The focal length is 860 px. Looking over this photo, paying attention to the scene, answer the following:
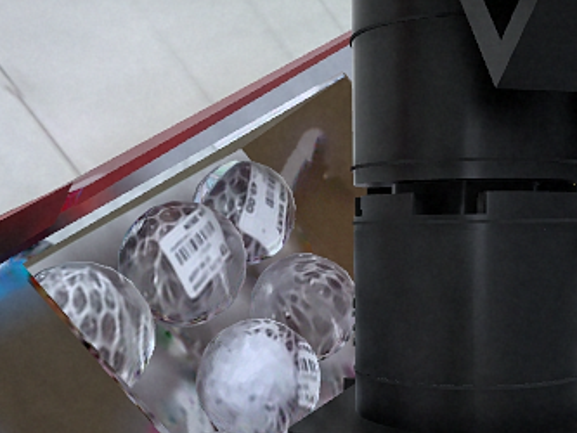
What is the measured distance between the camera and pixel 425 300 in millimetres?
190

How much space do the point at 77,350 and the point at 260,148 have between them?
0.827 ft

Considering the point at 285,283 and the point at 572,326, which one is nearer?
the point at 572,326

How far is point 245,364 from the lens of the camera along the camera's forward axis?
1.096 ft

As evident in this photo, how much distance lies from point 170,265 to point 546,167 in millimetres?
179

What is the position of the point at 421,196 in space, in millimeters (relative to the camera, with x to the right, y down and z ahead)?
(30, -5, 196)

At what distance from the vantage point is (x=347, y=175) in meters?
0.488

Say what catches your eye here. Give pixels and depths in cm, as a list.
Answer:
- mesh squish ball [200,269]: 33.5 cm

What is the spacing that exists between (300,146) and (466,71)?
0.301 metres

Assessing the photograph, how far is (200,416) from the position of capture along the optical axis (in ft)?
1.166

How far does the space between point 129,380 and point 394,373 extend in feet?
0.396

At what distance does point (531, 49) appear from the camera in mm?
153

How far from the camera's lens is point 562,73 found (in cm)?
15.9

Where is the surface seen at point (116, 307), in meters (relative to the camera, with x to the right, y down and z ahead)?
(-0.055, 0.029, 0.282)

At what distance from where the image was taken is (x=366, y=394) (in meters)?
0.205

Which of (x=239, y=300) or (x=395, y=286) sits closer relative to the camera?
(x=395, y=286)

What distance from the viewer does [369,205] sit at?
0.665ft

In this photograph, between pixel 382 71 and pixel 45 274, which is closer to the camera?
pixel 382 71
